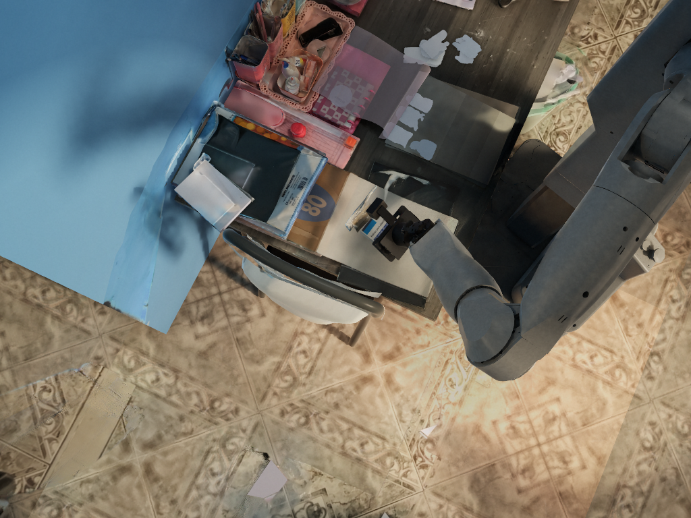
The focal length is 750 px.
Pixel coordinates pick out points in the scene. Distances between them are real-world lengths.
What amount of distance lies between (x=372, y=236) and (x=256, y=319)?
920 millimetres

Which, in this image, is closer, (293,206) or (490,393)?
(293,206)

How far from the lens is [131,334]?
2.574 m

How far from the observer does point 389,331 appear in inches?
102.91

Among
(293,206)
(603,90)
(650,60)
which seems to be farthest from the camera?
(293,206)

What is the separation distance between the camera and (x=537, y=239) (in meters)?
2.344

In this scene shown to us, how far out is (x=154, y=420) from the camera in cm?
252.3

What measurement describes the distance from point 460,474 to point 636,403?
0.666m

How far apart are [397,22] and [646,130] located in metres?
1.035

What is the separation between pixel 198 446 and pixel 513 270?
1.200m

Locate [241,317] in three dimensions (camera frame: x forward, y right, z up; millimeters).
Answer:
(2601, -361, -203)

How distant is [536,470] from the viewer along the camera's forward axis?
2.545 metres

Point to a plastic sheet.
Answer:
[491,101]

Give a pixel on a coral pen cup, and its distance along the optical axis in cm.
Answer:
[244,48], 191.4 cm

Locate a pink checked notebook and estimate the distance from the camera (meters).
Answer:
[330, 113], 1.938 meters

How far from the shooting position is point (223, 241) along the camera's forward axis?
2.650 metres

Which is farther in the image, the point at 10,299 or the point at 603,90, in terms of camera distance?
the point at 10,299

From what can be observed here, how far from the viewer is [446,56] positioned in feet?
6.587

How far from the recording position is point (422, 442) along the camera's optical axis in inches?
100.26

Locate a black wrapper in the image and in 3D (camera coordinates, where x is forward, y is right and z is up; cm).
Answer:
(436, 194), at (192.7, 23.4, 16.6)

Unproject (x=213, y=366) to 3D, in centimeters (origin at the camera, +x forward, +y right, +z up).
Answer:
(256.5, -45.3, -36.9)
